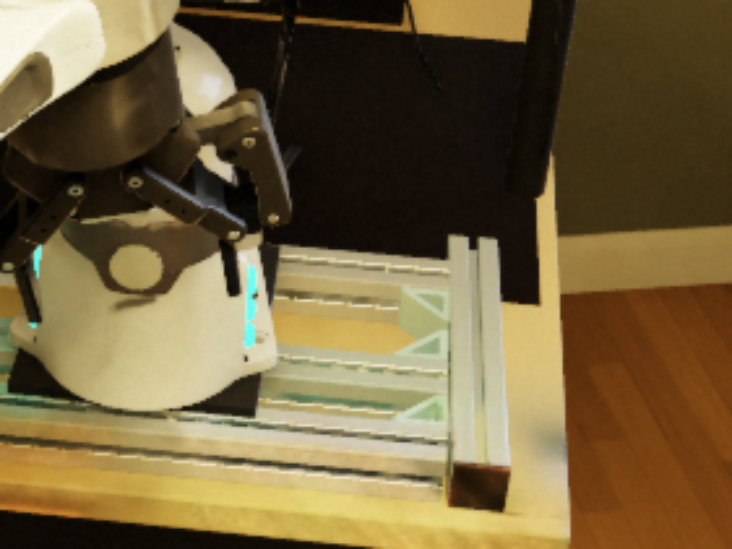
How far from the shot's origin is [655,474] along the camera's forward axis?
8.733 feet

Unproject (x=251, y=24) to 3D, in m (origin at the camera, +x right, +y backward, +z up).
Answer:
(-0.109, -1.843, 0.238)

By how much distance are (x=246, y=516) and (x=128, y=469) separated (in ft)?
0.282

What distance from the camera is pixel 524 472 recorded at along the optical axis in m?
1.339

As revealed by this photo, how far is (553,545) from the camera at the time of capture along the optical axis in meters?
1.291

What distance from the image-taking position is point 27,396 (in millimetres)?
1298

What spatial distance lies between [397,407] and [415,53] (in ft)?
1.792

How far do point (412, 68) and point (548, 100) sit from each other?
0.810 ft

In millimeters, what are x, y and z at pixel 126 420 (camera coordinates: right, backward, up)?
(-160, -1287, -98)

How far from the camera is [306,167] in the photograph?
163.9cm

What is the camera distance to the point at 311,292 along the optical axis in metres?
1.468

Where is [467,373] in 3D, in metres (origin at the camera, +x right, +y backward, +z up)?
(0.071, -1.363, -0.069)

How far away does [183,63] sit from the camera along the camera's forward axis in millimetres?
1194

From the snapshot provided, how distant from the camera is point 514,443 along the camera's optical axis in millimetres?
1364

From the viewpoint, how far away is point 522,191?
1.625 metres
